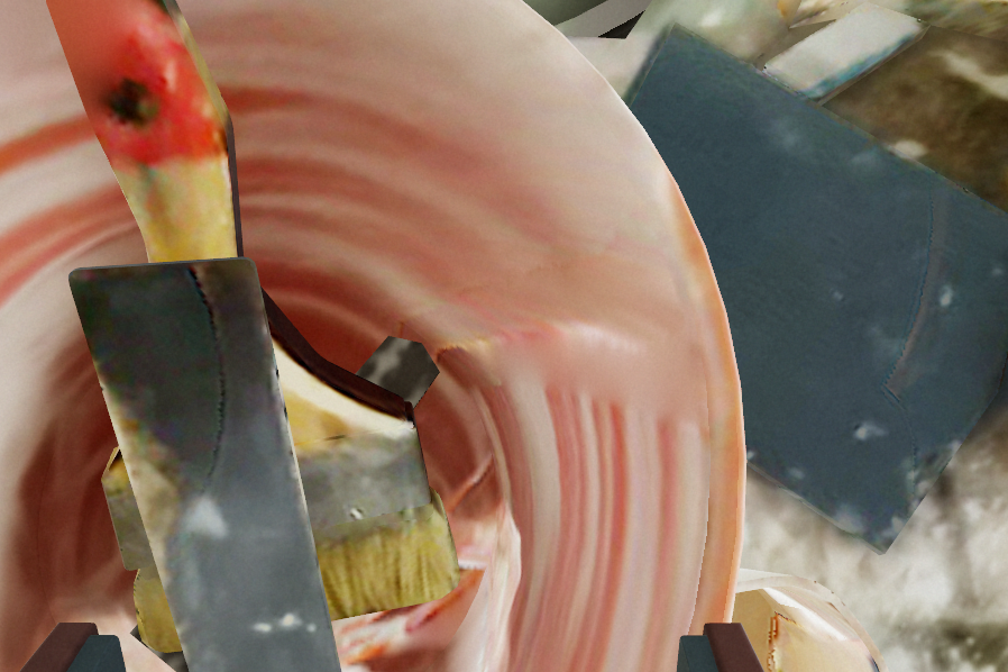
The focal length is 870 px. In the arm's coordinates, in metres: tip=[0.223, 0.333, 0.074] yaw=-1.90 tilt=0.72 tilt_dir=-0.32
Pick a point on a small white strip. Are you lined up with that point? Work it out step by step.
Small white strip: pixel (867, 26)
Going straight down, the gripper lands at: (469, 646)
Gap right in the image ≈ 0.163 m
Gap up in the image ≈ 0.244 m
Image right, in the arm's axes = (cos(yaw), sin(yaw)) = (cos(-1.90), sin(-1.90)) = (-0.323, -0.946)
Image up, in the arm's axes = (-sin(yaw), cos(yaw)) = (0.946, -0.323)
Move = gap right × image right + gap up × image up = 0.163 × (-0.323, -0.946) + 0.244 × (0.946, -0.323) = (0.178, -0.233) m
Target = tip + move = (0.223, 0.333) + (0.178, -0.233) = (0.401, 0.100) m
Length of the move = √(0.178² + (-0.233)²) = 0.293 m
Lined up (within 0.02 m)? 0.293 ≥ 0.02, so no
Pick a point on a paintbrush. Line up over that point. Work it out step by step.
Paintbrush: pixel (174, 134)
Going straight down, the gripper lands at: (469, 646)
Gap right in the image ≈ -0.068 m
Gap up in the image ≈ 0.119 m
Image right, in the arm's axes = (cos(yaw), sin(yaw)) = (cos(-1.90), sin(-1.90)) = (-0.323, -0.946)
Image up, in the arm's axes = (-sin(yaw), cos(yaw)) = (0.946, -0.323)
Move = gap right × image right + gap up × image up = -0.068 × (-0.323, -0.946) + 0.119 × (0.946, -0.323) = (0.135, 0.026) m
Target = tip + move = (0.223, 0.333) + (0.135, 0.026) = (0.358, 0.359) m
Length of the move = √(0.135² + 0.026²) = 0.137 m
Lined up before the move (within 0.02 m)? 0.137 ≥ 0.02, so no
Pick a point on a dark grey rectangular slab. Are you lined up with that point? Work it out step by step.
Dark grey rectangular slab: pixel (252, 572)
Going straight down, the gripper lands at: (469, 646)
Gap right in the image ≈ -0.067 m
Gap up in the image ≈ 0.022 m
Image right, in the arm's axes = (cos(yaw), sin(yaw)) = (cos(-1.90), sin(-1.90)) = (-0.323, -0.946)
Image up, in the arm's axes = (-sin(yaw), cos(yaw)) = (0.946, -0.323)
Move = gap right × image right + gap up × image up = -0.067 × (-0.323, -0.946) + 0.022 × (0.946, -0.323) = (0.042, 0.056) m
Target = tip + move = (0.223, 0.333) + (0.042, 0.056) = (0.265, 0.389) m
Length of the move = √(0.042² + 0.056²) = 0.070 m
Lined up (within 0.02 m)? 0.070 ≥ 0.02, so no
